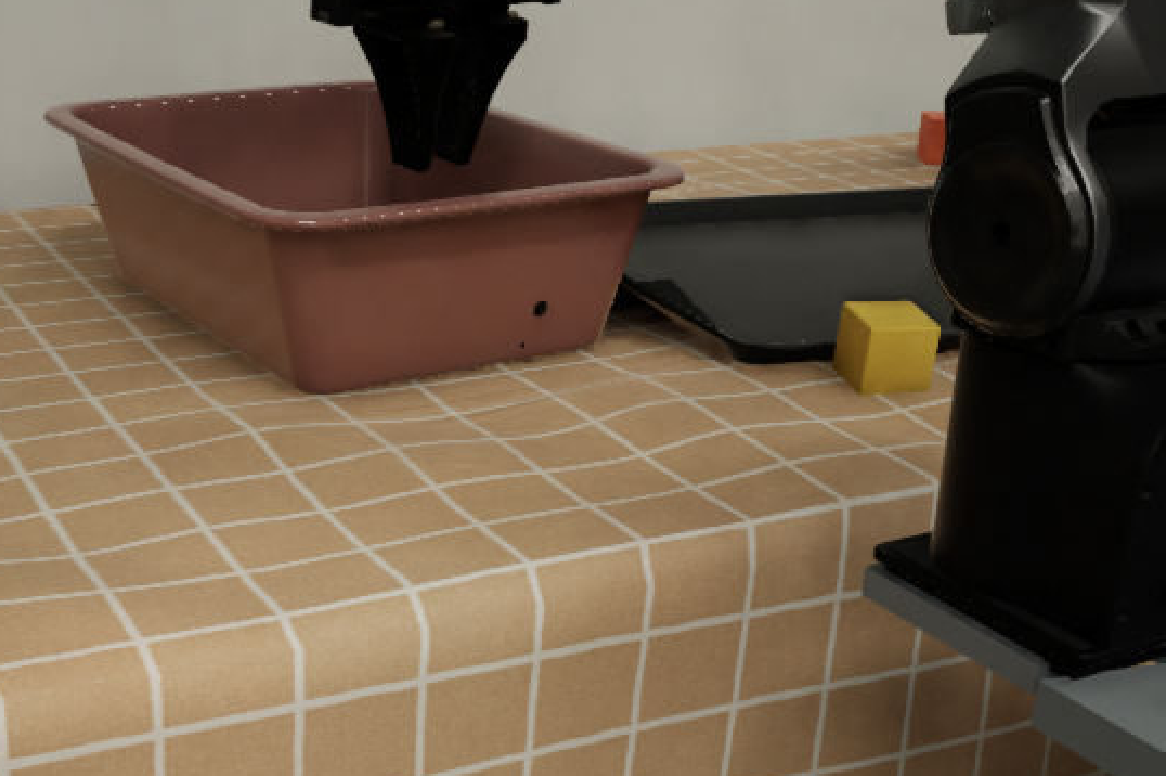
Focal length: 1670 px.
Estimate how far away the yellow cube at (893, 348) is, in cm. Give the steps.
Physical size ≈ 4.7 cm
Edges: (834, 348), (935, 348)
Apparent size = 935 - 834 = 101 px
Distance = focal length · physical size / apparent size = 1670 · 4.7 / 101 = 77.7 cm
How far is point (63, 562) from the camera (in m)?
0.591
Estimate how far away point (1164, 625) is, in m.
0.518
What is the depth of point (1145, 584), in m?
0.506
